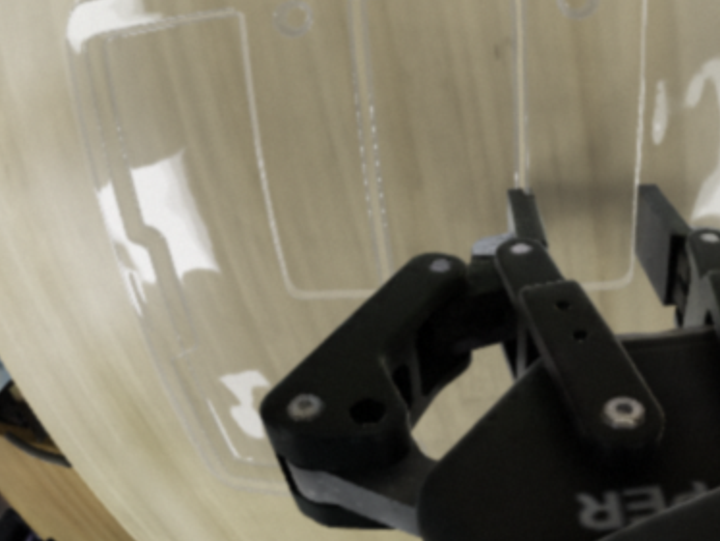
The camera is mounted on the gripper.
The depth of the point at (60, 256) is 22.3 cm.
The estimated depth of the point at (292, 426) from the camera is 8.1 cm.
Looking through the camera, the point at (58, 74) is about 17.8 cm away.
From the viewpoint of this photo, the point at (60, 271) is 22.8 cm away.
